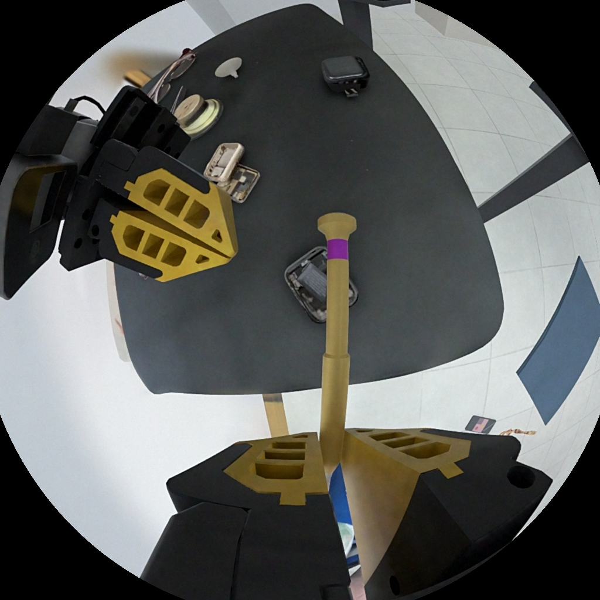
How far into the scene is the grey battery at [315, 287], counting from the camera? Report lengths in cm. Return JSON. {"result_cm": 14.1}
Which sits further from the lens, the round beige cylinder at [197, 118] or point [339, 241]? Return JSON. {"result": "round beige cylinder at [197, 118]"}
The phone at [476, 422] from the flat blue slab at [530, 373], distance? Report lengths in cm. Return JSON. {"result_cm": 31.3}
How far does the camera sit from the flat blue slab at [530, 373]? Report lengths in cm. Return JSON. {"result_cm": 51.5}
Could you estimate how far the black smartwatch at [336, 74] is from the camera? Report lengths in cm. Return JSON. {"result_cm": 12.1}
If I drew a straight line from the beige smartwatch case at [232, 153] to the grey battery at [315, 287], how long would it be? Report lengths in cm. Return JSON. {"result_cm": 14.7}
what is distance of the phone at [476, 422] to the camera
Report lengths in cm. Return JSON. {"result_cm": 59.5}
